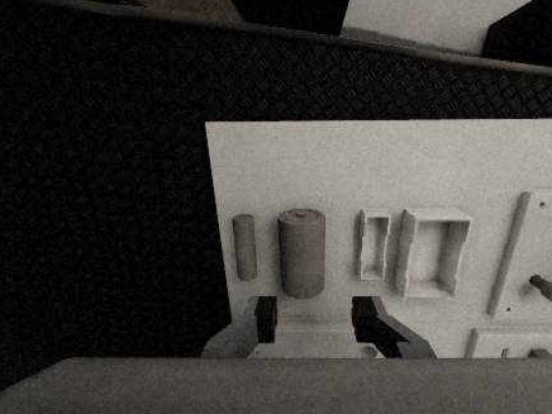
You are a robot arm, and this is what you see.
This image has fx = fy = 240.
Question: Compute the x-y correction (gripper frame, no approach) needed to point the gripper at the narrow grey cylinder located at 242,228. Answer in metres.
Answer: Go 0.050 metres left and 0.030 metres up.

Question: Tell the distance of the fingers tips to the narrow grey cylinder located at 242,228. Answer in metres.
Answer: Estimated at 0.073 metres.

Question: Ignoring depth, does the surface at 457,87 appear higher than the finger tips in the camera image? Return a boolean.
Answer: True.

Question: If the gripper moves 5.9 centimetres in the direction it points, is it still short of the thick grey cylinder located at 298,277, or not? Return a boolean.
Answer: False

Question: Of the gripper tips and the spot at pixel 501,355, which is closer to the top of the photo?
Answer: The gripper tips are closer to the top edge than the spot at pixel 501,355.

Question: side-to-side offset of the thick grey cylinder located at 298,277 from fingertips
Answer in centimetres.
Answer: Roughly 1.0 centimetres left.

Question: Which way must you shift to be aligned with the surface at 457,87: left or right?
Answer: Right, judging by the image.

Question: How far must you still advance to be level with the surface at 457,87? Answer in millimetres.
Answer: 61 millimetres ahead.

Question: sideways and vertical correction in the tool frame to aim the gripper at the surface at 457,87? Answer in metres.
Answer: Shift 0.096 metres right and 0.123 metres up.

